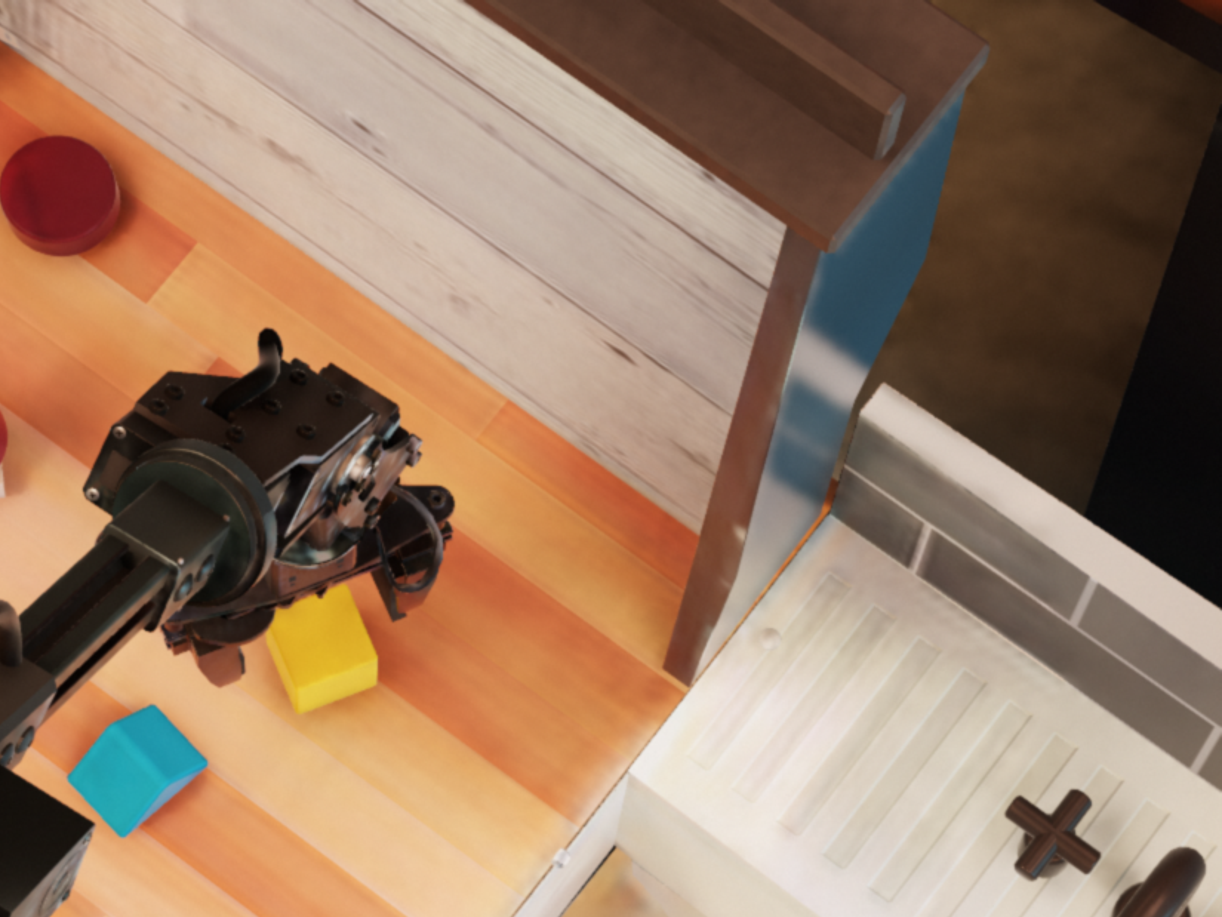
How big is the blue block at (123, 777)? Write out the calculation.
True span ≈ 4.0 cm
Edge pixels: (91, 807), (177, 728)
Apparent span = √((177 − 91)² + (807 − 728)²) = 117 px
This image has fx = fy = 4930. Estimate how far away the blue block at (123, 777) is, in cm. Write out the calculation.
Depth = focal length × true span ÷ apparent span = 4930 × 4.0 ÷ 117 = 168.5 cm
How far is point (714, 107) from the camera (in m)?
1.340
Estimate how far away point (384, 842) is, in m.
1.654
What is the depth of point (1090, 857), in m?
1.623
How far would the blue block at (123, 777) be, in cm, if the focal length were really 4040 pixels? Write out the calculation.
Depth = focal length × true span ÷ apparent span = 4040 × 4.0 ÷ 117 = 138.1 cm
